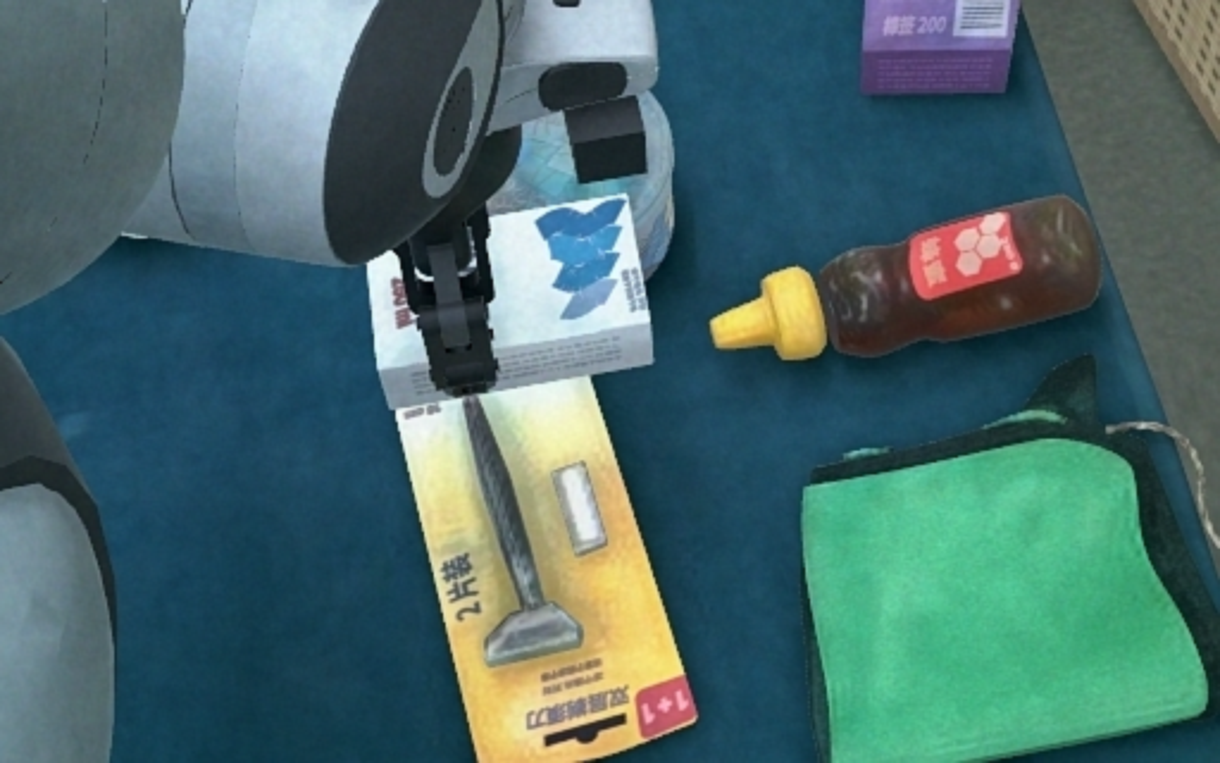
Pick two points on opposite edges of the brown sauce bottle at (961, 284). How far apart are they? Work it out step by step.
True span: about 5.3 cm
Opposite edges: (946, 221), (974, 335)
Apparent span = sqrt((974 - 946)^2 + (335 - 221)^2) = 117 px
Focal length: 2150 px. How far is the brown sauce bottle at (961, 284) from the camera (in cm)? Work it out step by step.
Depth = focal length * true span / apparent span = 2150 * 5.3 / 117 = 97.4 cm
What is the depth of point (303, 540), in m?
0.985
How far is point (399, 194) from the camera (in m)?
0.608
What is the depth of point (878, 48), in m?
1.043
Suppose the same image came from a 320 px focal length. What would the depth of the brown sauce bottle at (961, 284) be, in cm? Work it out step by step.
Depth = focal length * true span / apparent span = 320 * 5.3 / 117 = 14.5 cm
